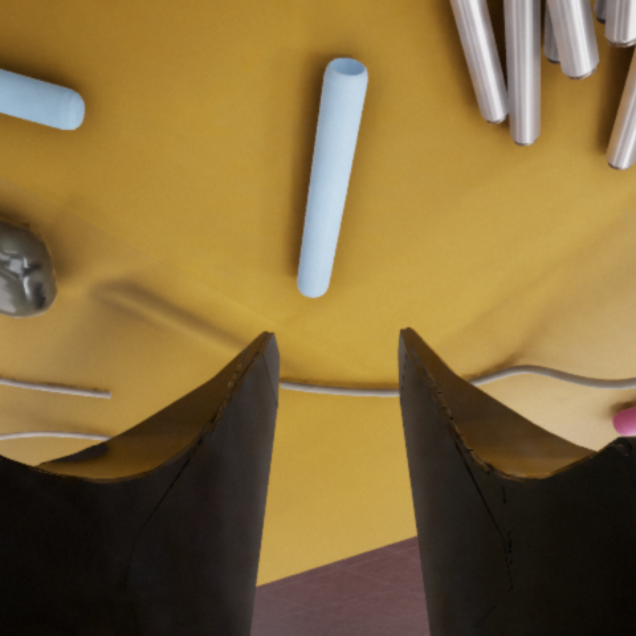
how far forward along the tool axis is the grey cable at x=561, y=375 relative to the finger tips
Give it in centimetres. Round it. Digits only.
6
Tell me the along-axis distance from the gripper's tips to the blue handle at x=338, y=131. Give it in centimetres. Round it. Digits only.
8
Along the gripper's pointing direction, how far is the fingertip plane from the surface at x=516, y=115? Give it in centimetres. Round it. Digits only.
8
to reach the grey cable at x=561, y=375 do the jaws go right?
Yes.
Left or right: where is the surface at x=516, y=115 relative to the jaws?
right
